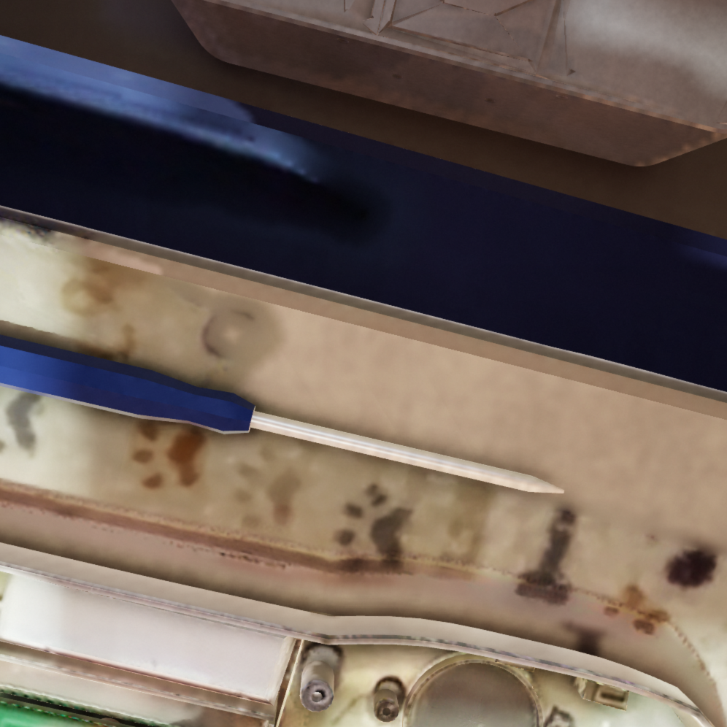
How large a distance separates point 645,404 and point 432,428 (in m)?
0.04

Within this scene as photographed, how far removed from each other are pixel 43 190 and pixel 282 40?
0.49 m

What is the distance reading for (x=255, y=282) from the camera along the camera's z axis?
137mm

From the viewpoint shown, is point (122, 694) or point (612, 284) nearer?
point (122, 694)

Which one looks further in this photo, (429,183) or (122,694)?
(429,183)

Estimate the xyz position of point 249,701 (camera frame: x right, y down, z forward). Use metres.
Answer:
(-0.019, 0.055, 0.131)

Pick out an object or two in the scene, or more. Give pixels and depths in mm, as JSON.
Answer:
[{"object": "screwdriver", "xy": [45, 361], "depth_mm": 130}]

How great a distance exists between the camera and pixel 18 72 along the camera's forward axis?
7.99 inches

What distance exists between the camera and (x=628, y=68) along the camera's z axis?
598 mm

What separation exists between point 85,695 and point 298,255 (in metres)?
0.12

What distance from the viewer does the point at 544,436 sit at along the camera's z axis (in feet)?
0.46

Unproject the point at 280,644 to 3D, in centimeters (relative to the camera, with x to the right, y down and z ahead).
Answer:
(-1.3, 4.5, 12.8)

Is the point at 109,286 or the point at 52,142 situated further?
the point at 52,142

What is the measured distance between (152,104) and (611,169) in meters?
0.73

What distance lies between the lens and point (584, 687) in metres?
0.13

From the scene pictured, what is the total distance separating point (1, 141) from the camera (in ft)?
0.67

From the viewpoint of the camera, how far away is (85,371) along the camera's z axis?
5.12 inches

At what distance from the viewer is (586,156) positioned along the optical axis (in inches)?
33.49
